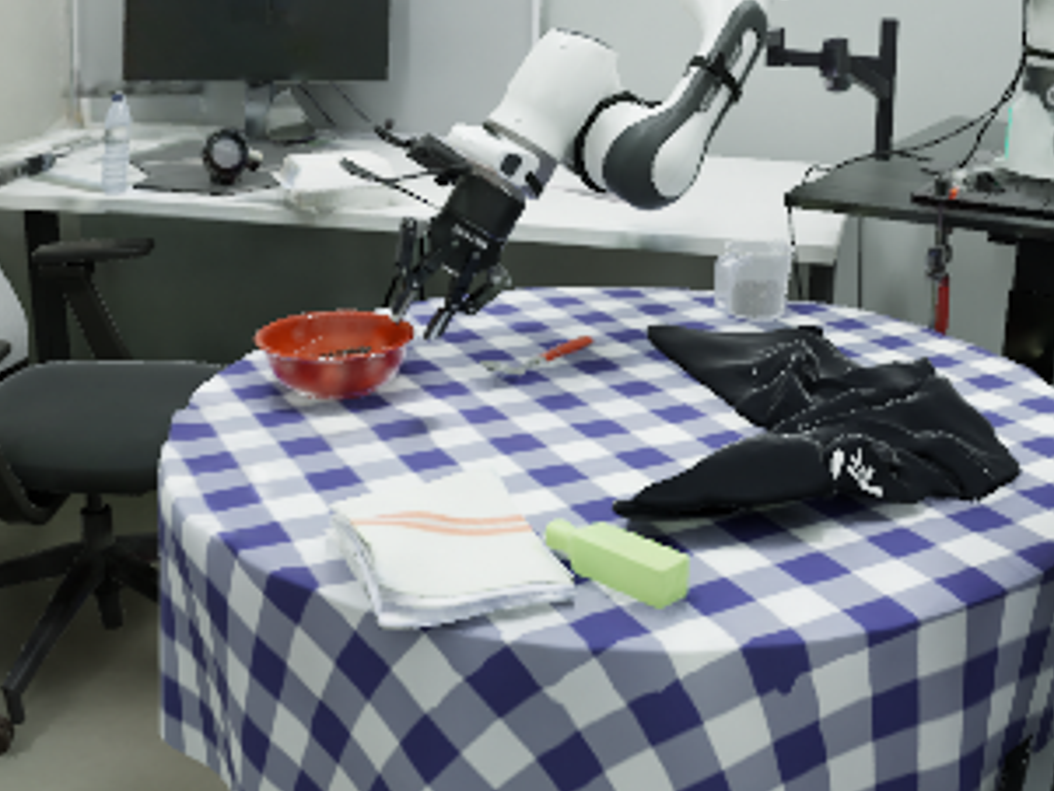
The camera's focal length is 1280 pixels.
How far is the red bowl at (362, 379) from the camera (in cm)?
128.0
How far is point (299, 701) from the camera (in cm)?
92.3
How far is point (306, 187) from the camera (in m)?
2.07
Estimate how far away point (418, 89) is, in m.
2.77
